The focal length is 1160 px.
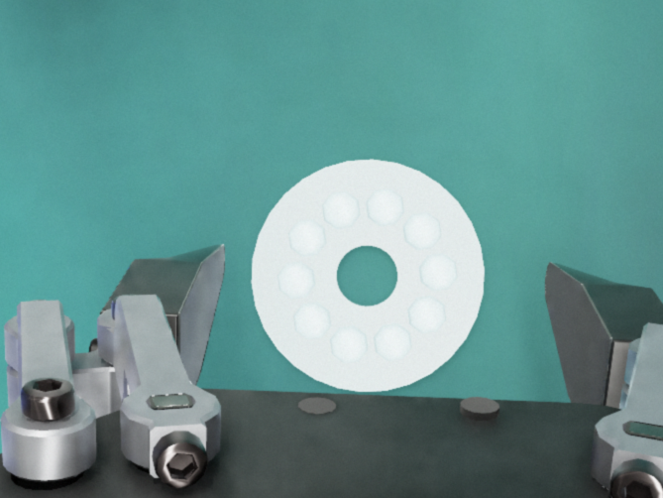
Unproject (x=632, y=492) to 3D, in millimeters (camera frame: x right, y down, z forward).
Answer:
(31, 25, 121)

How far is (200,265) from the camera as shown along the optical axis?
198 mm

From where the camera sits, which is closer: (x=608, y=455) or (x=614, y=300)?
(x=608, y=455)

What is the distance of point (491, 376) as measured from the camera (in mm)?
288

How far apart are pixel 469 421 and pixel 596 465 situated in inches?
0.74

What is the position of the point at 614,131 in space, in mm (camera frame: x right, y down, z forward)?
(69, -29, 287)

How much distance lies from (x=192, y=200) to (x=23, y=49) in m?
0.058

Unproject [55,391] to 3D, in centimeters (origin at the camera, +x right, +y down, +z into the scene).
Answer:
(-2.9, 1.5, 12.0)

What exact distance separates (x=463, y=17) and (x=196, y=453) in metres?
0.192

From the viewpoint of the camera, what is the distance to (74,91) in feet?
0.957

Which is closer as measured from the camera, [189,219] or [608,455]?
[608,455]

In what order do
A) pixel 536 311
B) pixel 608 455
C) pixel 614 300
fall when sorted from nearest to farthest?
pixel 608 455
pixel 614 300
pixel 536 311

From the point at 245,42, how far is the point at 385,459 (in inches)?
7.04

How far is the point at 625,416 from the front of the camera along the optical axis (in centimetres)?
12.9

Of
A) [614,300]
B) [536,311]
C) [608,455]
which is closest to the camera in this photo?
[608,455]

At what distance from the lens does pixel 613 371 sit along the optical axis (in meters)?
0.176

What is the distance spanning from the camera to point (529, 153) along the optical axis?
0.287 meters

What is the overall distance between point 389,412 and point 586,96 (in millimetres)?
165

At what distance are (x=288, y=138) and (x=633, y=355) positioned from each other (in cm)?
14.0

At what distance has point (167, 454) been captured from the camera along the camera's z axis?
11.8 cm

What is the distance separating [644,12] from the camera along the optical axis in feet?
0.938

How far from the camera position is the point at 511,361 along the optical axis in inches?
11.34
